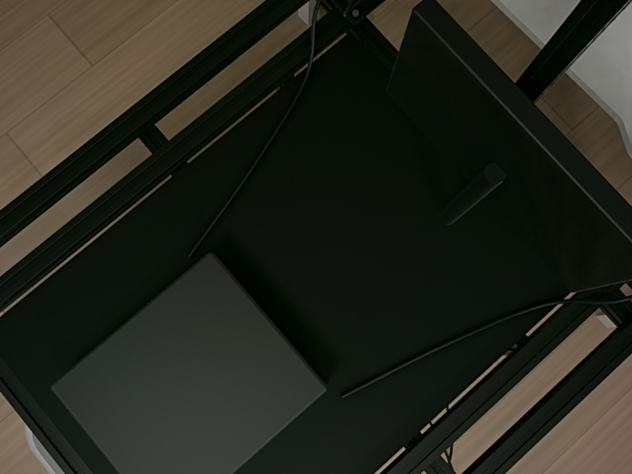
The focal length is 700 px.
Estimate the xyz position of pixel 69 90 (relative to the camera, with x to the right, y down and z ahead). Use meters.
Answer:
(-0.634, -0.377, 1.799)

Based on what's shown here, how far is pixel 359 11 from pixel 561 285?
0.476 meters

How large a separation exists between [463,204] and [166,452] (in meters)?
0.471

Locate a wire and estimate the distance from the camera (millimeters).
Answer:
(287, 113), 993 millimeters

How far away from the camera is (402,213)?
0.980 meters

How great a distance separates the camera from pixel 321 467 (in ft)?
3.027

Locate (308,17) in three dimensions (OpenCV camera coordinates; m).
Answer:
(-0.018, -0.563, 1.797)

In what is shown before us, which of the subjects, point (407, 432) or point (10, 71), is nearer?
point (407, 432)

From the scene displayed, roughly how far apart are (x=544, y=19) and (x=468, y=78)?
0.477m

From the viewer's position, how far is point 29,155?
5.804ft

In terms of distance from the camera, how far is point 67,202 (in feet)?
5.746

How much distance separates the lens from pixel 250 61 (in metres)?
1.821

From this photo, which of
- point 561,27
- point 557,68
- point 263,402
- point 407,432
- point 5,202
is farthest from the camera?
point 5,202

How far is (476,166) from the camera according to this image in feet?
2.584

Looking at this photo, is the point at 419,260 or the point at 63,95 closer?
the point at 419,260

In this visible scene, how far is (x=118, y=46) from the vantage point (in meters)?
1.821

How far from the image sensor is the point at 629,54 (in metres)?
1.044

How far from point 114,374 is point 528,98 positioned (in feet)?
1.908
